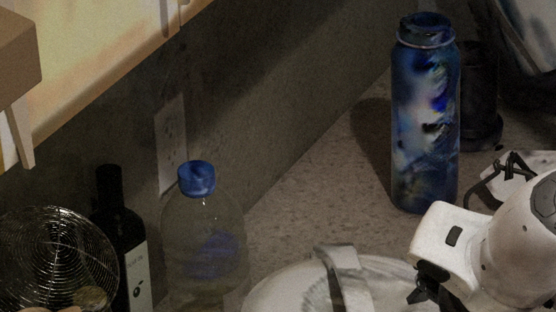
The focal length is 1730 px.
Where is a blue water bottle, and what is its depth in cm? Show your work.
Location: (437, 125)
Edge pixels: (391, 113), (459, 113)
Span in the image = 459 - 391 = 68 px
True span ≈ 9.3 cm
Distance = focal length × true span / span in the image = 1730 × 9.3 / 68 = 236.6 cm
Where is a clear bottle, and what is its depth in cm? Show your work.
Location: (211, 284)
Edge pixels: (166, 276), (250, 265)
Span in the image = √((250 - 166)² + (276 - 265)²) = 85 px
True span ≈ 10.0 cm
Distance = focal length × true span / span in the image = 1730 × 10.0 / 85 = 203.5 cm
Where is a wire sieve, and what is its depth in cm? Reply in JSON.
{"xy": [47, 207], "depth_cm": 184.6}
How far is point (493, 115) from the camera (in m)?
2.532
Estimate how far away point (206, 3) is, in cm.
161.5
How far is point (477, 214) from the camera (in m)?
1.548
